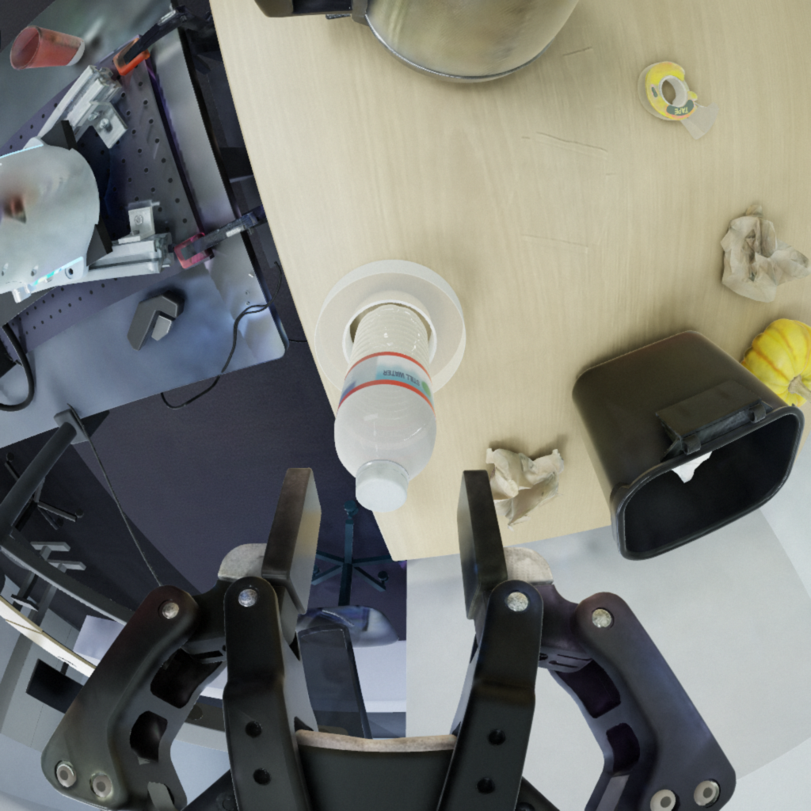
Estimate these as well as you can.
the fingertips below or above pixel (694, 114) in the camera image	below
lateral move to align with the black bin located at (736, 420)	right: 25 centimeters
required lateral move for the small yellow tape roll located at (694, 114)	right
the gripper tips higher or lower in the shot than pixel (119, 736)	higher
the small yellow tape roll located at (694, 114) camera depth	22 centimeters
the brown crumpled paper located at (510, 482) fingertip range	31 centimeters
